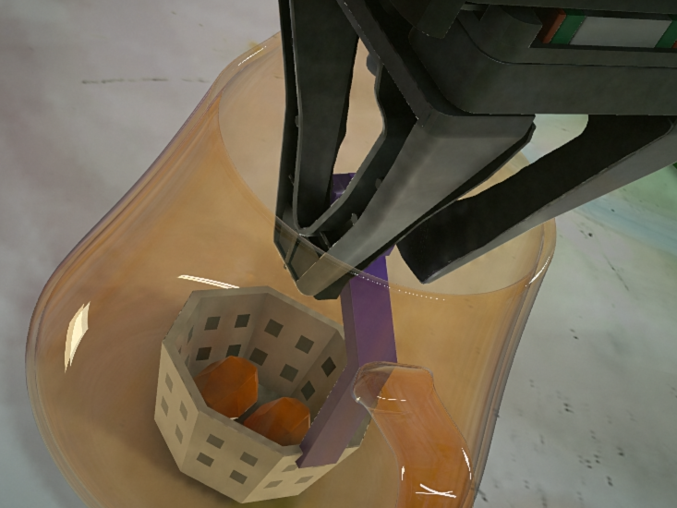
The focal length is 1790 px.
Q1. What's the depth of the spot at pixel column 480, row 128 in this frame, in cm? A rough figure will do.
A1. 29

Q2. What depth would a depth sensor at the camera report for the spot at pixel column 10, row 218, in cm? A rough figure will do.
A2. 43

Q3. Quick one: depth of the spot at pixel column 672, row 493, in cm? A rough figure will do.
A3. 46

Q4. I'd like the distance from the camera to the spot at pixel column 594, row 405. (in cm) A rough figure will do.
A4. 47

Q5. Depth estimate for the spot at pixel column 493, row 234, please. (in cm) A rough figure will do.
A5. 35

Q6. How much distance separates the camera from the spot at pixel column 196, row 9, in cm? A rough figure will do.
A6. 53

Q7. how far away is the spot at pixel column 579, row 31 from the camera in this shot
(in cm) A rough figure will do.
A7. 28

